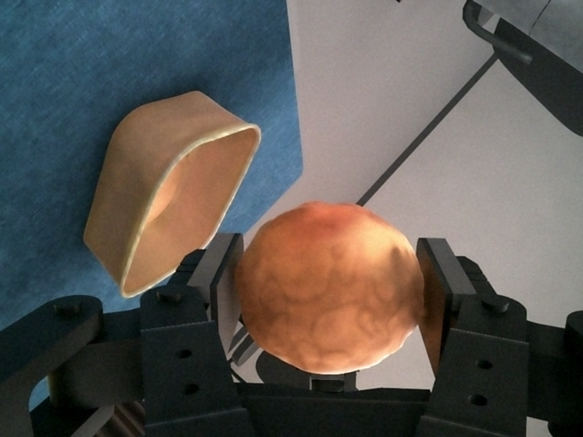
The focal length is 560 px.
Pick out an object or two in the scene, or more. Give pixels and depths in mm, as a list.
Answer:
- beige open box [162,205]: 522 mm
- orange brown ball [314,311]: 126 mm

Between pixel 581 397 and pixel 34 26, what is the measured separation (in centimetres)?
28.0

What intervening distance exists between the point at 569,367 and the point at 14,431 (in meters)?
0.10

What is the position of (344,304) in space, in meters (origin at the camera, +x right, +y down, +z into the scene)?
(0.012, 0.019, 0.125)

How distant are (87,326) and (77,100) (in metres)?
0.27

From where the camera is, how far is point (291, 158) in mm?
743

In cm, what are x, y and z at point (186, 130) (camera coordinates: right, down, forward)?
(-7.2, -6.1, 38.7)

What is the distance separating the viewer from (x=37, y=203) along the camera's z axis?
0.38 metres

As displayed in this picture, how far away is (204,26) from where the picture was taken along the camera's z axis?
15.26 inches

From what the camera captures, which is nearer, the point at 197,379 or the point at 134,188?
the point at 197,379

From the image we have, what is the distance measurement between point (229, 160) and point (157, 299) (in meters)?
0.37

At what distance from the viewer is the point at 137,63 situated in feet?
1.18

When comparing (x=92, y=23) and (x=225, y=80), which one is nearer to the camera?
(x=92, y=23)

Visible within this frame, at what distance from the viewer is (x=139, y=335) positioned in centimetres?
10.9

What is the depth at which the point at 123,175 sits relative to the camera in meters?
0.39

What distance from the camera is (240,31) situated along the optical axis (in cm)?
42.8

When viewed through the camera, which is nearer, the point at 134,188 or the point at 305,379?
the point at 305,379

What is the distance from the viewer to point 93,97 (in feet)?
1.14
